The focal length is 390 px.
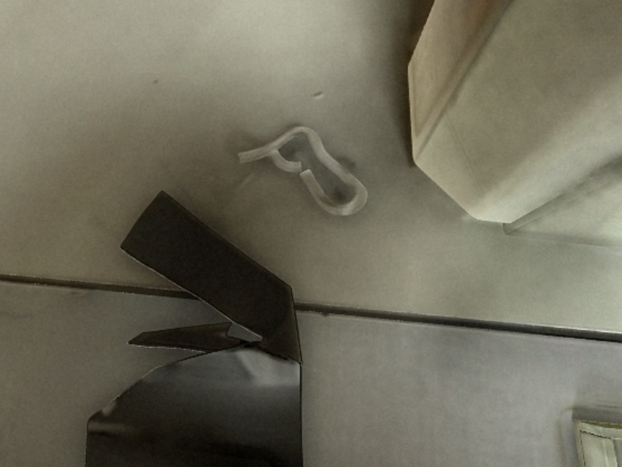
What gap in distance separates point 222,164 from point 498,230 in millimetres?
119

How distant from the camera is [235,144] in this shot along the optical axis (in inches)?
6.70

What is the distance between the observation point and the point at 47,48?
0.180m

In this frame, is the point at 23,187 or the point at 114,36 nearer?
the point at 23,187

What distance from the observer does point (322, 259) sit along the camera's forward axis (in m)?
0.156

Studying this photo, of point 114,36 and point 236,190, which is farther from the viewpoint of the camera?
point 114,36

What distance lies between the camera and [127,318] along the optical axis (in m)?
0.143

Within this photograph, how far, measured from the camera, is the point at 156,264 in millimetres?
145

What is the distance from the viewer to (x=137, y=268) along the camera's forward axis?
0.148 meters

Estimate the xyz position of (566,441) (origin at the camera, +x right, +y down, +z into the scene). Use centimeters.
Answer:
(8.6, 7.1, 14.2)

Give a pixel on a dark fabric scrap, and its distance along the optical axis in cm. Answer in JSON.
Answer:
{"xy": [154, 456], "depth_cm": 12.6}

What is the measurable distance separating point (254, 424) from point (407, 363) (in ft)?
0.192

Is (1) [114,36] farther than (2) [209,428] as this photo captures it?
Yes

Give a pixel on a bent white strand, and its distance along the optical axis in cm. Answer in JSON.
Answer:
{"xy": [317, 147], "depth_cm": 16.7}

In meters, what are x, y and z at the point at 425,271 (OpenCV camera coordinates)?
(0.043, 0.014, 0.158)

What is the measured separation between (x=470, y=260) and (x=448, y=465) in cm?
7.4

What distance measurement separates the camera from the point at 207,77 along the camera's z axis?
0.181m

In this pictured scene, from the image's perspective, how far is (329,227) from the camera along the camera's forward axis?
160 mm
